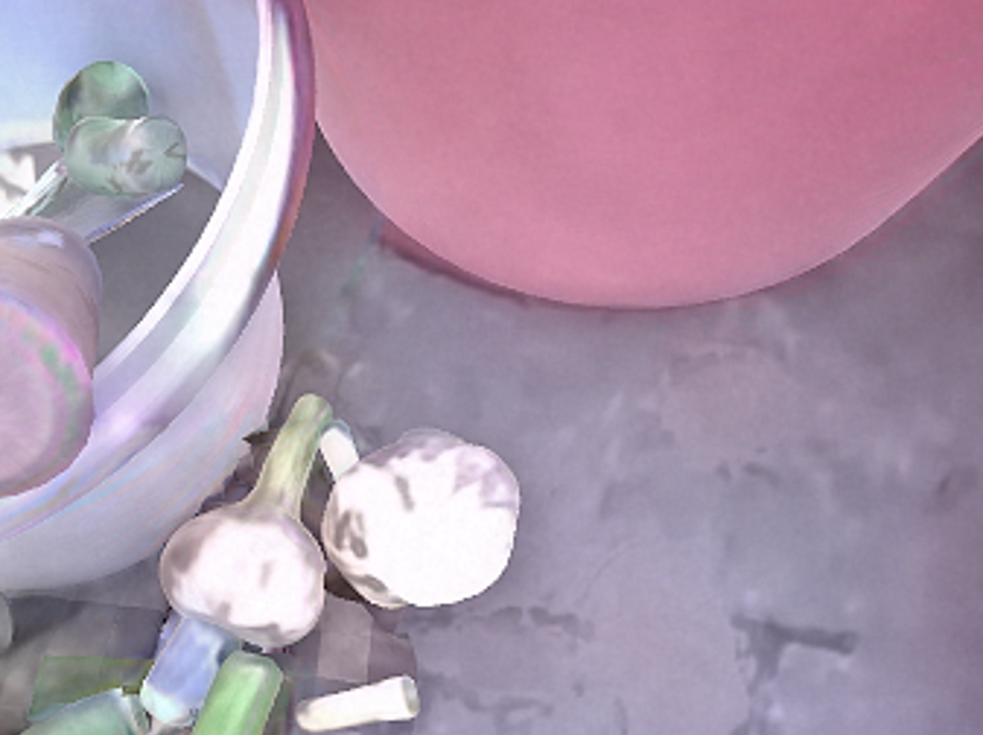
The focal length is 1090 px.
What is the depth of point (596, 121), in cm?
21.3
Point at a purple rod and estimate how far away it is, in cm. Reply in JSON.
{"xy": [10, 316], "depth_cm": 12.3}
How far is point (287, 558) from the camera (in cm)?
27.0
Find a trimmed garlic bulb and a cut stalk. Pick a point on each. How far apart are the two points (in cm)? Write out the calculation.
Trimmed garlic bulb: pixel (409, 514), depth ≈ 26.9 cm
Cut stalk: pixel (129, 158), depth ≈ 25.6 cm
Offset across the image ≈ 10.8 cm
Depth offset = 26.9 - 25.6 = 1.3 cm
Distance = √(offset across the image² + depth offset²) = √(10.8² + 1.3²) = 10.9 cm
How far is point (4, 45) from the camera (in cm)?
31.1
